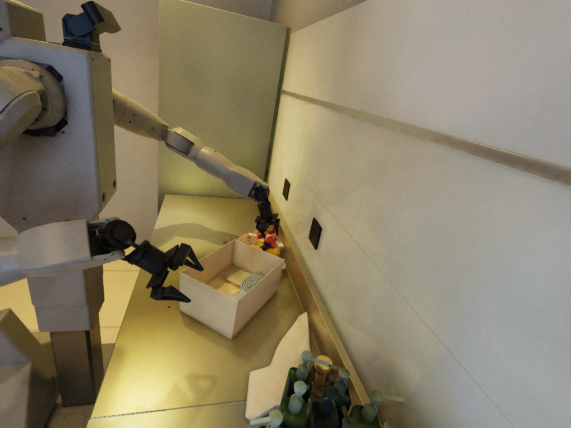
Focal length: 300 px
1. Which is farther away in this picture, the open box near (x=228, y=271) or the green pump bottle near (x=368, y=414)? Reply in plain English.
The open box.
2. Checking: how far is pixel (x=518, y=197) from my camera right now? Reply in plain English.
That's 40.5 centimeters.
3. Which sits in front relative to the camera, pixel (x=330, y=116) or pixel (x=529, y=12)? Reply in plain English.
Pixel (x=529, y=12) sits closer.
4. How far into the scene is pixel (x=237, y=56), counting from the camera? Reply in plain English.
Depth: 158.4 centimeters.
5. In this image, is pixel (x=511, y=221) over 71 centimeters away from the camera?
no
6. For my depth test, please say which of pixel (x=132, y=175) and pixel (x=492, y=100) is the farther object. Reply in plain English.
Pixel (x=132, y=175), I'd say.
